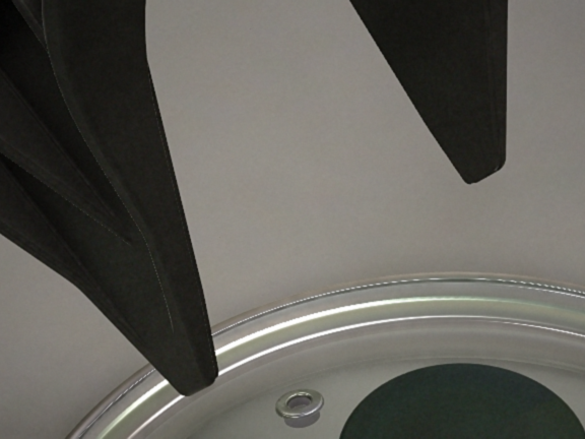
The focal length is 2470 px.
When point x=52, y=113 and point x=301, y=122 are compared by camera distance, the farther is point x=301, y=122.
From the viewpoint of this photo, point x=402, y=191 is 63 cm away.
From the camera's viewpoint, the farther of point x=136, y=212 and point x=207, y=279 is point x=207, y=279.
